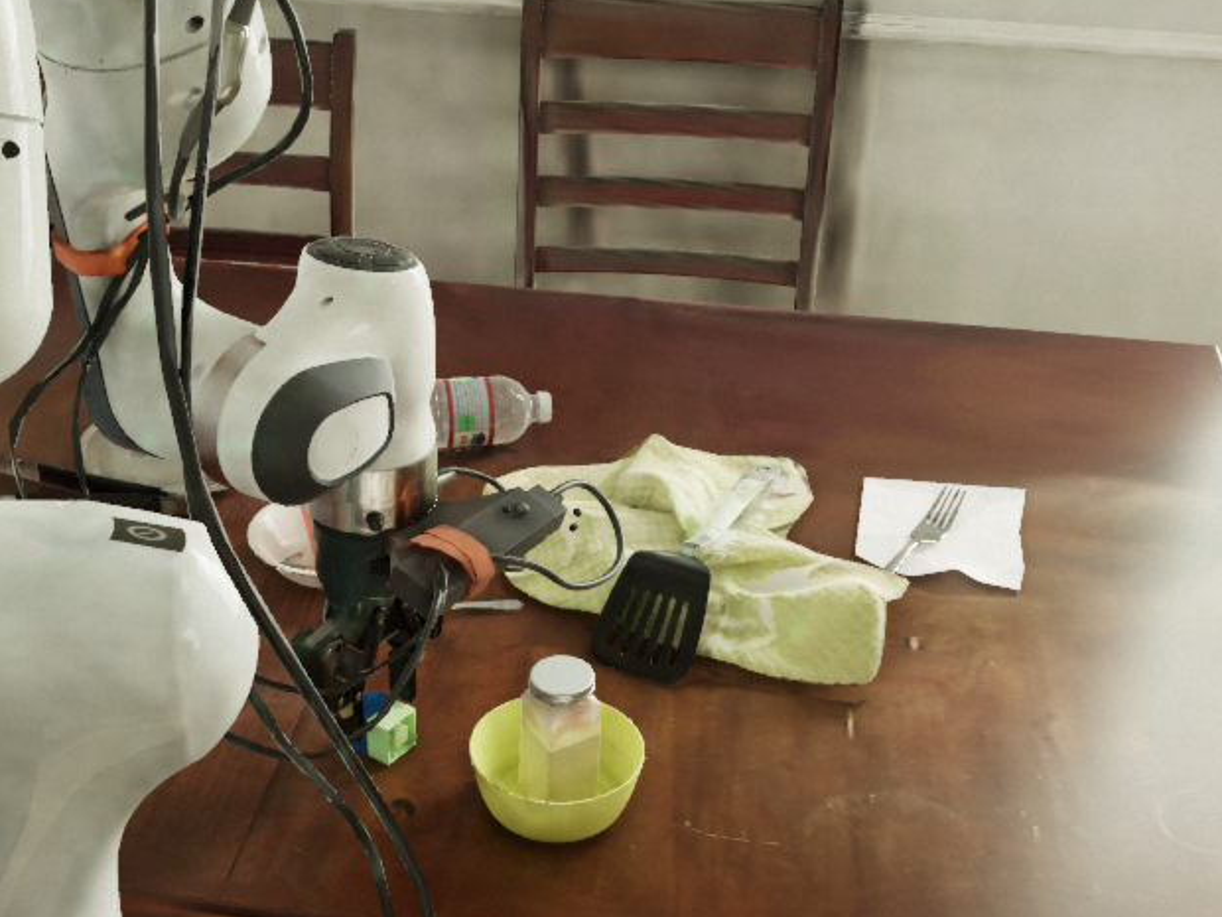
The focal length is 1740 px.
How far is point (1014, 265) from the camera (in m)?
2.407
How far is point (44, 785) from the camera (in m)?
0.642
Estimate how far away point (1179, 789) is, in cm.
123.6
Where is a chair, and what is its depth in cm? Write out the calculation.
Pixel: (600, 30)
Edge pixels: (518, 138), (829, 153)
Span in the image = √((829 − 518)² + (153 − 138)²) = 311 px
Real span ≈ 41.0 cm
Distance = focal length × real span / span in the image = 1740 × 41.0 / 311 = 229.4 cm
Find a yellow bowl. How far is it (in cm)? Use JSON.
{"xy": [491, 756], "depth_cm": 122.2}
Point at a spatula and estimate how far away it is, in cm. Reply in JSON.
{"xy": [678, 568], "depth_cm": 134.5}
